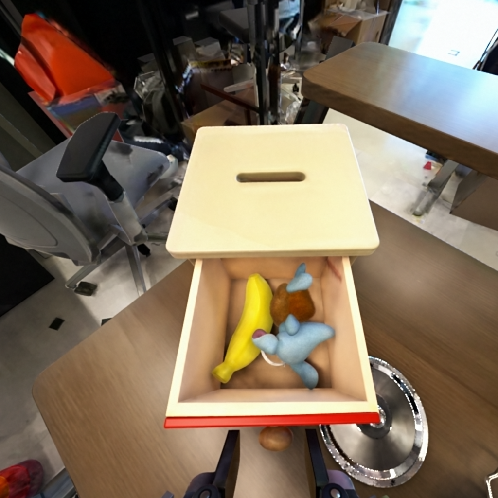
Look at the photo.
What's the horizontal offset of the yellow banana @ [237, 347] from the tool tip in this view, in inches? 1.2 in to the left
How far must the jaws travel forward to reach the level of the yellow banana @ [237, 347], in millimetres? About 33 mm
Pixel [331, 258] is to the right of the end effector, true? Yes
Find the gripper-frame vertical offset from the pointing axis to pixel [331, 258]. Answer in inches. 5.0 in up
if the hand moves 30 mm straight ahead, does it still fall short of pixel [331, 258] Yes
